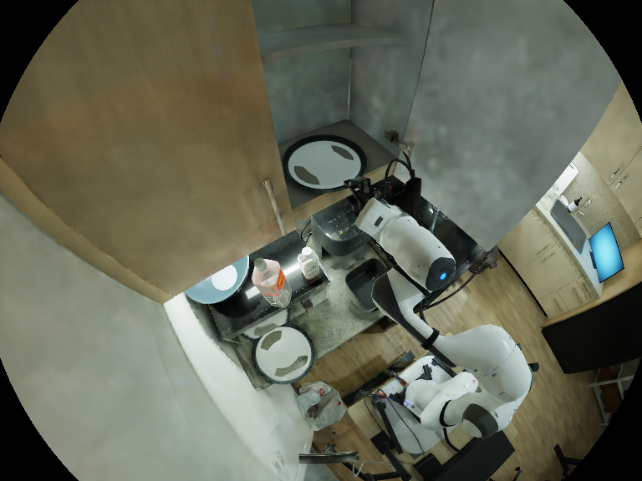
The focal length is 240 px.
Straight-line distance, pixel (420,61) to the small plastic bottle at (311,266): 674 mm.
Between the white plastic bag at (331,408) and the small plastic bottle at (311,266), the one closer to the camera is the small plastic bottle.
Straight-line distance, the dark-rimmed disc at (341,170) to pixel (426,194): 279 mm.
Of the dark-rimmed disc at (341,170) and pixel (420,61), the one farther from the camera is the dark-rimmed disc at (341,170).
distance from pixel (460,288) to the white plastic bag at (331,408) is roughly 1147 mm
Between pixel (426,194) and pixel (219,190), the more distant from the lens is pixel (426,194).
Pixel (490,362) and pixel (297,433) are 1036 mm apart.
Judging by eye, pixel (460,288) is 1151 mm from the camera.
